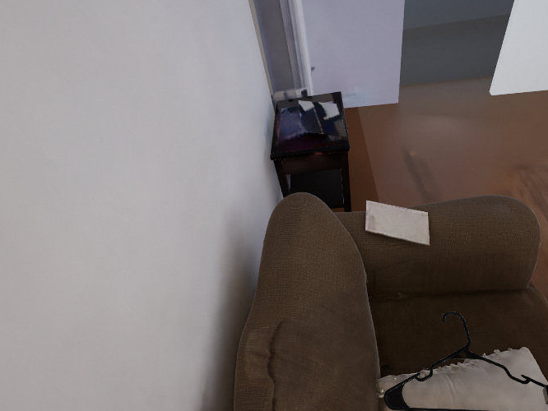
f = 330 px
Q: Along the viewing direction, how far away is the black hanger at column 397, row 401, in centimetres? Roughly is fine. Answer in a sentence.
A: Relative to the camera, the black hanger at column 397, row 401 sits at a depth of 79 cm.
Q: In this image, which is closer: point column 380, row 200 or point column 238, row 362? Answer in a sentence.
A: Of the two, point column 380, row 200 and point column 238, row 362, the one nearest the camera is point column 238, row 362.
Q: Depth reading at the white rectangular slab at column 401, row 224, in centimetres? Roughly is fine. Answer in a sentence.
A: The distance from the camera to the white rectangular slab at column 401, row 224 is 105 cm.
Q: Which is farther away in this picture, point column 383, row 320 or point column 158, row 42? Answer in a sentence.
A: Of point column 383, row 320 and point column 158, row 42, the one sitting further away is point column 383, row 320.
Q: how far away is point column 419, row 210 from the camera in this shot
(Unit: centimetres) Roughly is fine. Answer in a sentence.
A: The range from the camera to point column 419, row 210 is 109 cm.
